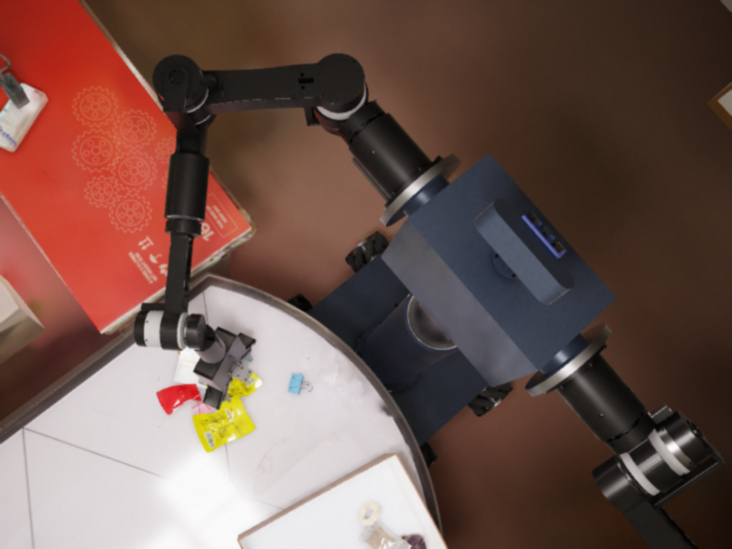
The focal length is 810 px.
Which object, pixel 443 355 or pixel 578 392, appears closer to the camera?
pixel 578 392

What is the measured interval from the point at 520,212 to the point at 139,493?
0.924m

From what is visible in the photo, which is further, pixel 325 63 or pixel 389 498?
pixel 389 498

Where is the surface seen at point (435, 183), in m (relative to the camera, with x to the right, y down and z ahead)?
(0.112, -0.148, 1.309)

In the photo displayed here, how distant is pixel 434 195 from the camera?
4.276 ft

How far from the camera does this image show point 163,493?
1591 mm

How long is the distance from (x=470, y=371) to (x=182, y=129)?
1.221 m

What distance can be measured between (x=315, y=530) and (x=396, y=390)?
2.063 feet

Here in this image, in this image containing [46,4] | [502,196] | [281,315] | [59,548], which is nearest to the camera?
[502,196]

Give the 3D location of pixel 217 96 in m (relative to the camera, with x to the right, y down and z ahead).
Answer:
(-0.234, -0.280, 1.271)

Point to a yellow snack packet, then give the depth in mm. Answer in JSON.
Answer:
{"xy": [232, 416], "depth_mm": 1634}

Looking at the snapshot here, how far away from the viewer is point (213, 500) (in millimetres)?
1603

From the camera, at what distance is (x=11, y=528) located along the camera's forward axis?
1.533 metres

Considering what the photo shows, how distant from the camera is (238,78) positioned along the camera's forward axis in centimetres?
127.3

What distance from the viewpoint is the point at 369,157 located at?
1323 millimetres

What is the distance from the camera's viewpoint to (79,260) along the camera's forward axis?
5.759ft

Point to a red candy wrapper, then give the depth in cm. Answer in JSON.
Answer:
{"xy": [185, 393], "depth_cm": 163.1}

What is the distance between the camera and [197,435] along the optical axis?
160.9cm

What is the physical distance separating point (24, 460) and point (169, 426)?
279 millimetres
